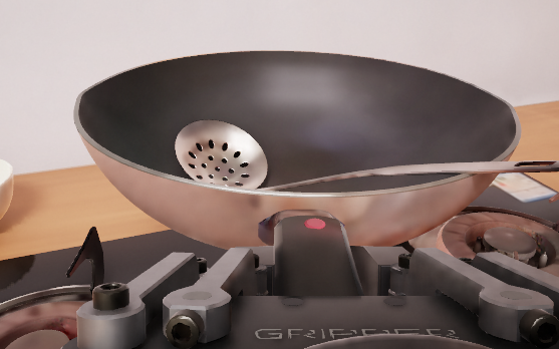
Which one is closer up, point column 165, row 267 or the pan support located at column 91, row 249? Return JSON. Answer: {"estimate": "point column 165, row 267"}
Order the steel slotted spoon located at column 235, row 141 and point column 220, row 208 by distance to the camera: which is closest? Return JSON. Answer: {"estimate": "point column 220, row 208"}
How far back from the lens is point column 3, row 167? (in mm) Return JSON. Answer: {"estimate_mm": 558}
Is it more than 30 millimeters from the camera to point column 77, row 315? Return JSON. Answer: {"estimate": true}
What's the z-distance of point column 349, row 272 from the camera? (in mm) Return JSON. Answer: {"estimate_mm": 163}
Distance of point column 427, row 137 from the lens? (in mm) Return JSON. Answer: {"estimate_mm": 408}
